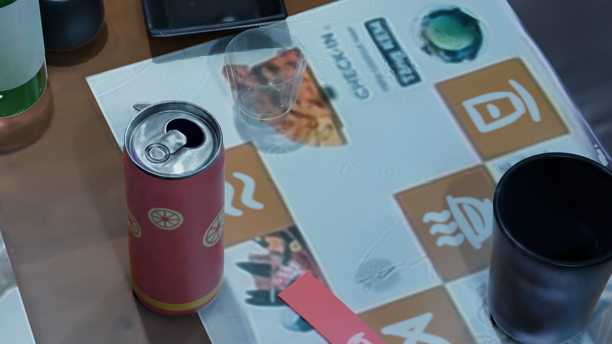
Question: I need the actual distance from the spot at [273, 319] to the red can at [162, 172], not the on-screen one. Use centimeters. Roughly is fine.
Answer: Roughly 16 centimetres.

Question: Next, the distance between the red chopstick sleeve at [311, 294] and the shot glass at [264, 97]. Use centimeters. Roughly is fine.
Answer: Roughly 13 centimetres.

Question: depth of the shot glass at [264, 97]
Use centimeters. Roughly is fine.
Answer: Roughly 112 centimetres.

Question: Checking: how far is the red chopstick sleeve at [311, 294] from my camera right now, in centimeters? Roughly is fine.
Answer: Roughly 107 centimetres.

